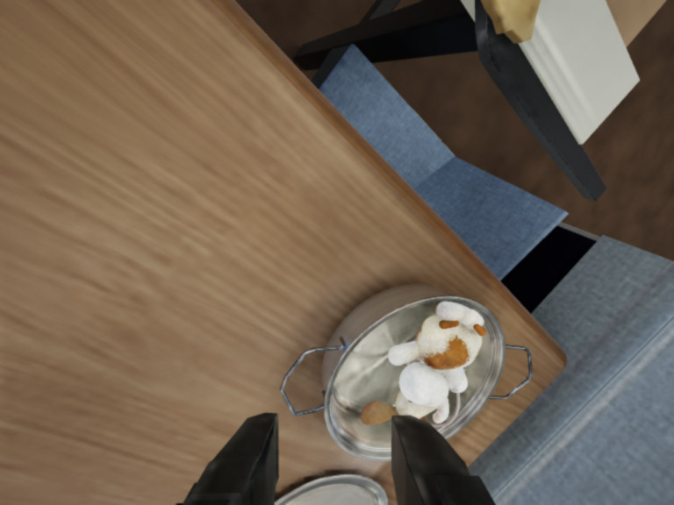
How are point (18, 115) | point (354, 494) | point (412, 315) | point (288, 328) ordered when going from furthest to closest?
point (354, 494)
point (412, 315)
point (288, 328)
point (18, 115)

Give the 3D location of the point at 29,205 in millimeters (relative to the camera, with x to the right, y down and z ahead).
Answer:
(-110, -17, 138)

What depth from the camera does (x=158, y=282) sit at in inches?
6.43

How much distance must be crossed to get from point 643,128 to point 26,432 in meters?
1.483

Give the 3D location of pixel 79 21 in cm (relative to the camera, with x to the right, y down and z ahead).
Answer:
(-8.2, -7.4, 12.3)

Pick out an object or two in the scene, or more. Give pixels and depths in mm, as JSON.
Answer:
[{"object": "white toy", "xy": [456, 348], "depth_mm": 195}]

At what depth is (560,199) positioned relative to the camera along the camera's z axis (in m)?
1.138

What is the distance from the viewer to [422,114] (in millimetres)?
899

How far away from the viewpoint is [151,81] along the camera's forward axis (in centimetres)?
13.5

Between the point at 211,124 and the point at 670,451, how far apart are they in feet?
0.981

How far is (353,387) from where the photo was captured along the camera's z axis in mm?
221

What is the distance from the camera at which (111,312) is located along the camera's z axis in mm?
162

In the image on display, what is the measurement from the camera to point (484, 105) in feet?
3.089

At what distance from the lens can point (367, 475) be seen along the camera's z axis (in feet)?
0.845

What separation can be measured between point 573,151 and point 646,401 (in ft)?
0.555

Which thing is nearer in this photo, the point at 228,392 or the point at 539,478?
the point at 228,392

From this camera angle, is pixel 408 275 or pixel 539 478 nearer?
pixel 408 275

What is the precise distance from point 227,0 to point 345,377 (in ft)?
0.599
